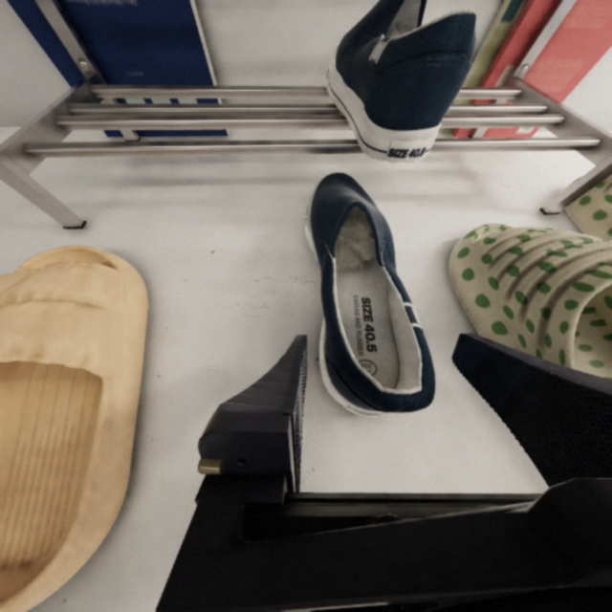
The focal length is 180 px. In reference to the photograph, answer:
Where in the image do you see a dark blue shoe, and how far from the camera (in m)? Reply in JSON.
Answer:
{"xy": [369, 332], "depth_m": 0.159}

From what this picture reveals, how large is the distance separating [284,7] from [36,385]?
0.515 m

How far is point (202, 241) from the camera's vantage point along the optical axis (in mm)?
229

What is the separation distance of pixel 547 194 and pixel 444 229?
20.8cm

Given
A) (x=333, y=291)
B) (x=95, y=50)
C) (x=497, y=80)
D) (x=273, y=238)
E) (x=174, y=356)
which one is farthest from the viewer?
(x=497, y=80)

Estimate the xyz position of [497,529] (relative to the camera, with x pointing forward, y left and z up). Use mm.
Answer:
(29, -31, -36)

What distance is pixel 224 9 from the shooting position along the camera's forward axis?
253 mm

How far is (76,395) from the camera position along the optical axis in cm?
13.3

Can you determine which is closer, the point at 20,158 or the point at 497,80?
the point at 20,158

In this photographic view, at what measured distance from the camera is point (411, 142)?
154mm

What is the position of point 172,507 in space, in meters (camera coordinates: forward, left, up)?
(0.123, 0.089, -0.135)

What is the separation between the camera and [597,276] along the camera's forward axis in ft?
0.411

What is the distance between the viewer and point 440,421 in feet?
0.486

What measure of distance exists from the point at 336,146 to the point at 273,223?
109 millimetres

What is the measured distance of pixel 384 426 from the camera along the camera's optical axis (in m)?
0.146

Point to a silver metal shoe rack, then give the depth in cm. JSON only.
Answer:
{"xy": [32, 140], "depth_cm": 18.9}

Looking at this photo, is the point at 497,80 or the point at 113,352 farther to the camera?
the point at 497,80

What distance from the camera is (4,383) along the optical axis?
0.135m

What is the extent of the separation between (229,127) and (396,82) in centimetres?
19.0
